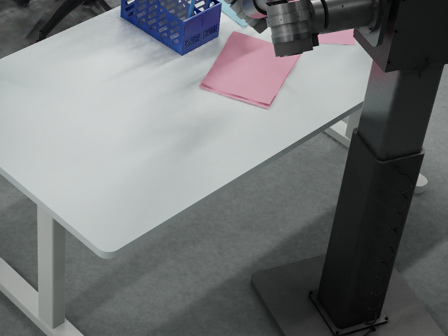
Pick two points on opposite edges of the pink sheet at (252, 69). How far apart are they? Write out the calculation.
Physical span ~ 21.7 cm
Edges: (218, 55), (282, 82)
Apparent span = sqrt((282 - 218)**2 + (82 - 55)**2) = 69 px
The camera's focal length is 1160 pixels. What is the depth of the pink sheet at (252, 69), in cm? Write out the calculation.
Depth = focal length * physical span / apparent span = 1160 * 21.7 / 69 = 364.8 cm
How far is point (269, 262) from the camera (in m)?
3.92
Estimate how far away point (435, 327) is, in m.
3.71
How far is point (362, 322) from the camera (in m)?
3.67
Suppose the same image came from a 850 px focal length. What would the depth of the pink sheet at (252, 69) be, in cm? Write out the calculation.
Depth = focal length * physical span / apparent span = 850 * 21.7 / 69 = 267.3 cm
